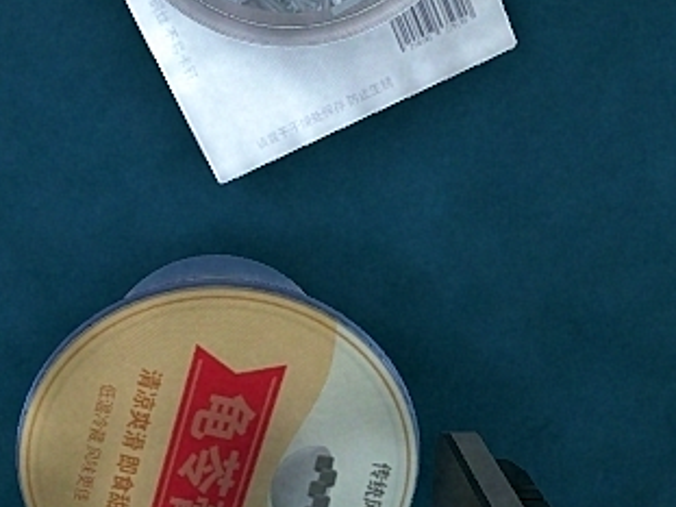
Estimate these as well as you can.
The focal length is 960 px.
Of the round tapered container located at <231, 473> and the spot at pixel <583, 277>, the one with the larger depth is the spot at pixel <583, 277>.
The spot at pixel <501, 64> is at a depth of 21.1cm.
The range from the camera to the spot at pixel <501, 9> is 18.9cm.
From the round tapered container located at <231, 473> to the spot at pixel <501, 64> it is 10.3cm.
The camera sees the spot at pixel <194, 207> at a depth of 21.3cm.
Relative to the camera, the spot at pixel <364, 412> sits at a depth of 17.9cm.
